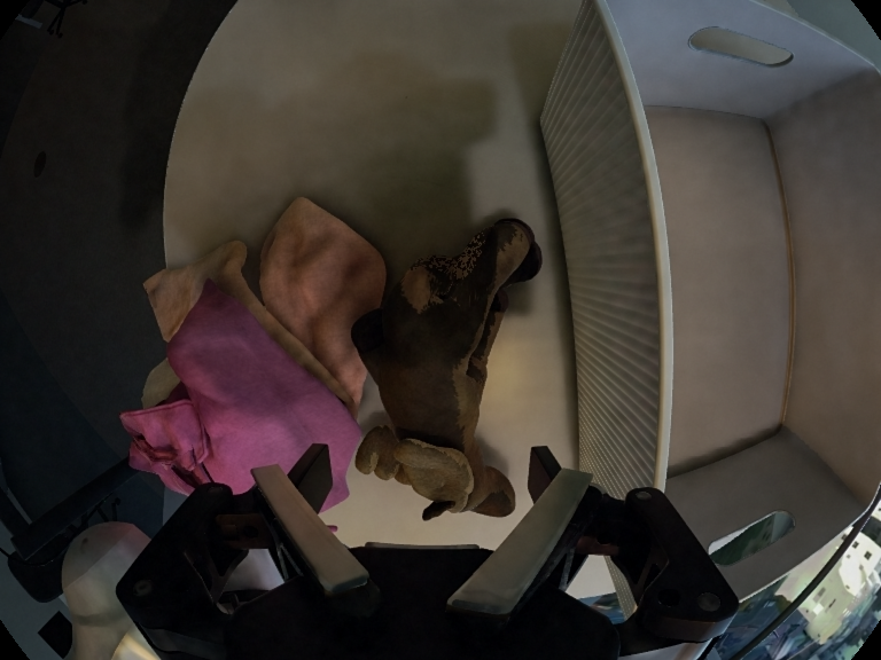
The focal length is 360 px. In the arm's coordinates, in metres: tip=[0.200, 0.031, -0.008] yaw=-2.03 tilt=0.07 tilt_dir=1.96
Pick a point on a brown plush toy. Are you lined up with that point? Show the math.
Brown plush toy: at (437, 313)
Where the gripper would land: (436, 408)
Error right in the picture ≈ 0.001 m
Error up in the picture ≈ 0.056 m
Picture right, in the arm's axes = (cos(yaw), sin(yaw)) = (cos(-2.03), sin(-2.03)) = (-0.443, -0.896)
Picture up, in the arm's axes = (-sin(yaw), cos(yaw)) = (0.896, -0.443)
Move = error right × picture right + error up × picture up = 0.001 × (-0.443, -0.896) + 0.056 × (0.896, -0.443) = (0.050, -0.026) m
New position = tip + move = (0.200, 0.031) + (0.050, -0.026) = (0.250, 0.005) m
Distance to move = √(0.050² + (-0.026)²) = 0.056 m
Lined up (within 0.02 m)? 0.056 ≥ 0.02, so no
